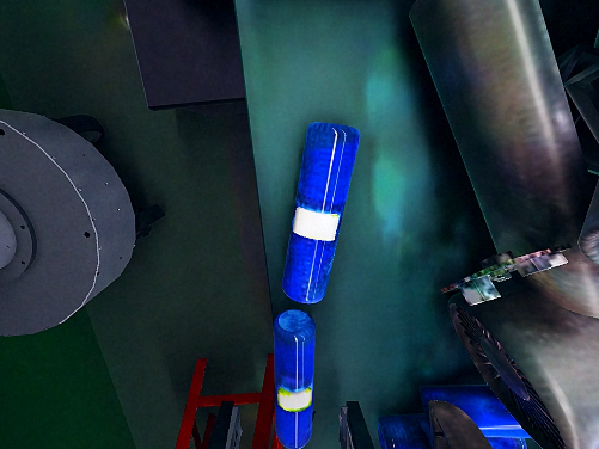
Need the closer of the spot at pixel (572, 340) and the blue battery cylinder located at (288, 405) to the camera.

the spot at pixel (572, 340)

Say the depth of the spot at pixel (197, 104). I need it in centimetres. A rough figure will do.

about 45 cm

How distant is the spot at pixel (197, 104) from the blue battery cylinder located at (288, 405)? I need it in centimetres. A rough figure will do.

about 50 cm

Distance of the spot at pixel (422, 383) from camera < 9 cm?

no

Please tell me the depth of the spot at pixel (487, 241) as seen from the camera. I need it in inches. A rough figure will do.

about 4 in

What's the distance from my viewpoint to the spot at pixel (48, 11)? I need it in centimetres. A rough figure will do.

about 64 cm

